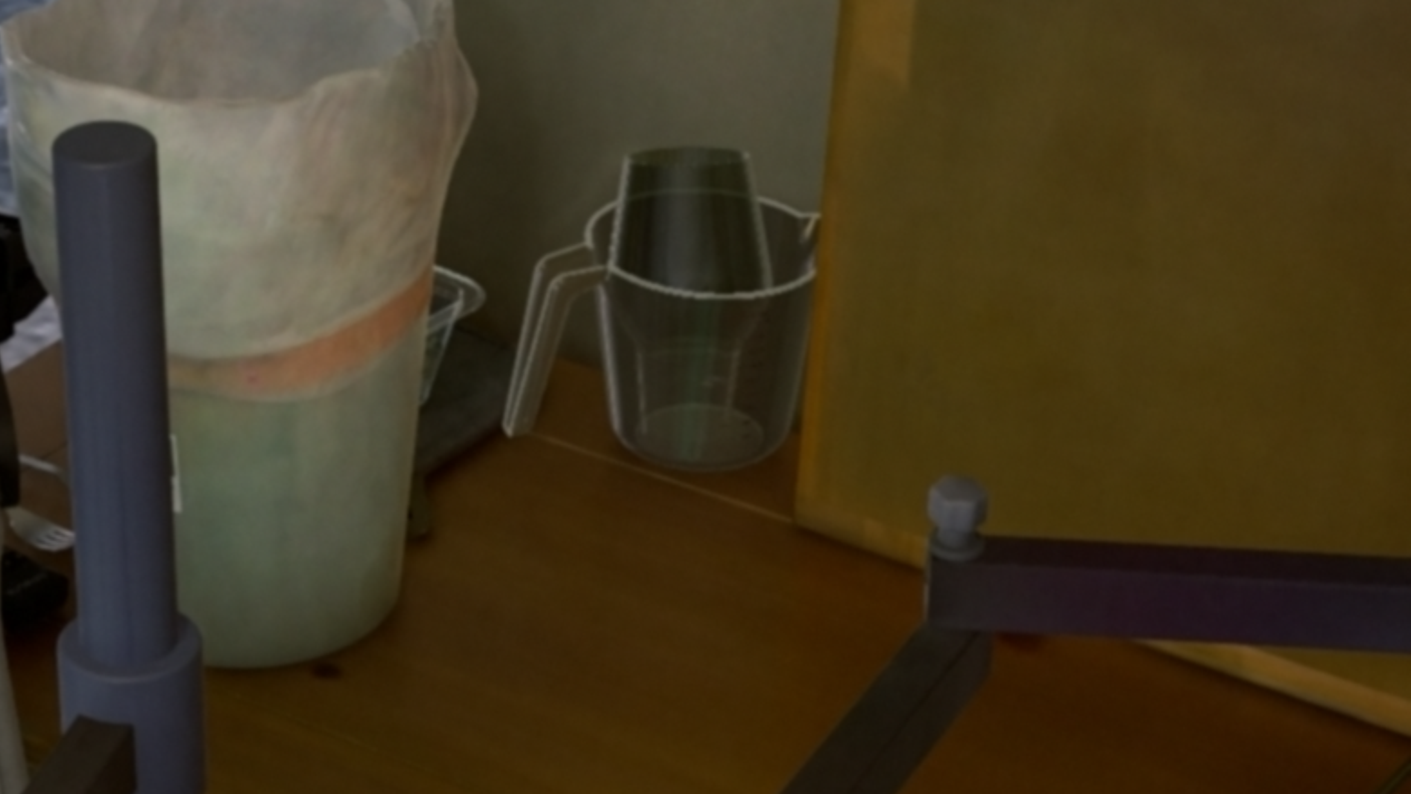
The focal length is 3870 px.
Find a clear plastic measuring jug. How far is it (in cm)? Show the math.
Position in the image: (737, 373)
Edges: (530, 295), (804, 350)
Apparent size = sqrt((804 - 530)^2 + (350 - 295)^2) = 279 px
True size: about 15.3 cm
Depth = focal length * true size / apparent size = 3870 * 15.3 / 279 = 212.2 cm
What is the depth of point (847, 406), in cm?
204.2
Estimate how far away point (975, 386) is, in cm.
199.2
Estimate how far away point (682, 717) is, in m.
1.924
